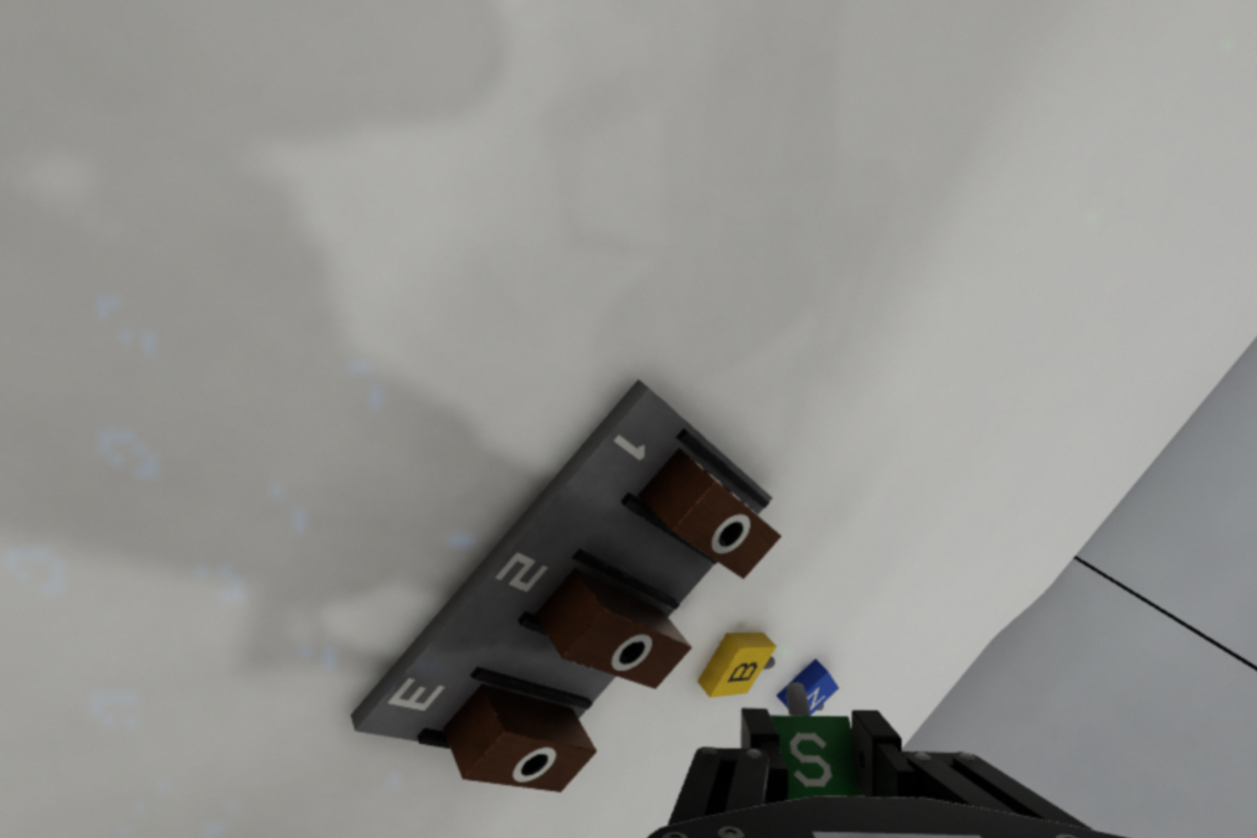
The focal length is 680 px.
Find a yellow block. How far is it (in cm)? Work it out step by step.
Position in the image: (727, 680)
Endpoints: (707, 694), (764, 633)
Size in the image = sqrt((764 - 707)^2 + (694 - 633)^2) = 83 px
Physical size: about 3.5 cm
Depth = focal length * physical size / size in the image = 680 * 3.5 / 83 = 28.7 cm
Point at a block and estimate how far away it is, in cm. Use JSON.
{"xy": [701, 495], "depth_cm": 18.5}
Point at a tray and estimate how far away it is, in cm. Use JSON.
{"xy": [541, 548], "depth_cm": 18.9}
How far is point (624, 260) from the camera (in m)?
0.166
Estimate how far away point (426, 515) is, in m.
0.173
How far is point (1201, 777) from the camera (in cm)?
39.3
